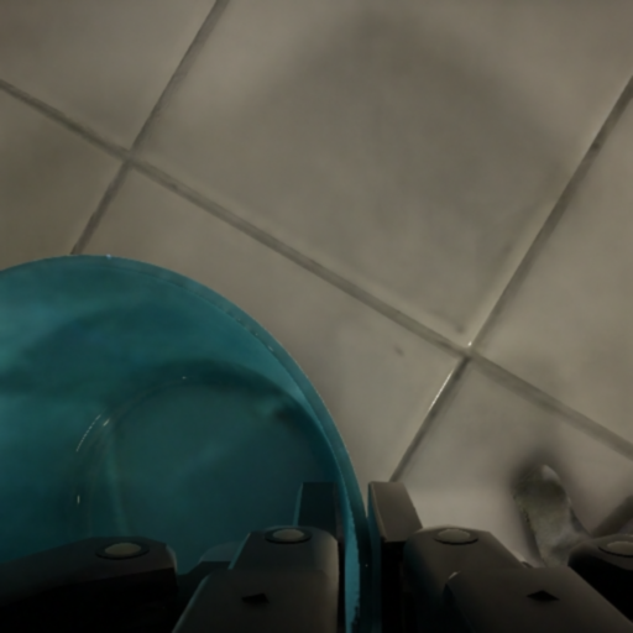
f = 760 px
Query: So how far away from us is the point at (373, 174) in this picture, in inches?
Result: 7.9 in
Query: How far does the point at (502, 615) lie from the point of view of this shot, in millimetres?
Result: 57 mm
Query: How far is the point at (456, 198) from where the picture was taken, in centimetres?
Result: 19.6 cm
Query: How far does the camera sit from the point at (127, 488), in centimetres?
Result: 17.9 cm
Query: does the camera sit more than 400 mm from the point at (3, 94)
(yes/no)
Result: no
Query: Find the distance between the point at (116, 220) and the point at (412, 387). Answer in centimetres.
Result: 9.7 cm
